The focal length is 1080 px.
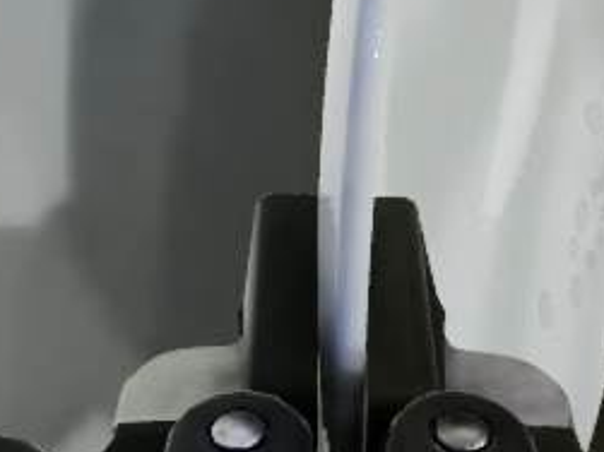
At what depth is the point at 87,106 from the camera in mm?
132

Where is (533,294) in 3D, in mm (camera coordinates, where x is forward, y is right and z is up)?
(281, 59, -17)

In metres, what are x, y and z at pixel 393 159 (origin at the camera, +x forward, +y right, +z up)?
(0.173, 0.015, 0.011)

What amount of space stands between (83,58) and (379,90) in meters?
0.050

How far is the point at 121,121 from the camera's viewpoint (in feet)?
0.455

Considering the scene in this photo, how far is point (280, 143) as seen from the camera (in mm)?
181

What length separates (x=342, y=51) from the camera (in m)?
0.097

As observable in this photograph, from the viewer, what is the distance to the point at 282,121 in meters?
0.180

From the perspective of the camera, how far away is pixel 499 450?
0.290 ft

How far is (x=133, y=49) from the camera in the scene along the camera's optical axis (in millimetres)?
137

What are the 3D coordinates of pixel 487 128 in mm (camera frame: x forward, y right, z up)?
(225, 39, 20)

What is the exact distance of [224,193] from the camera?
0.168 m

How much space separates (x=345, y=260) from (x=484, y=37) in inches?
4.83

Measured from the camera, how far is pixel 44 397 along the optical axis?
0.139m
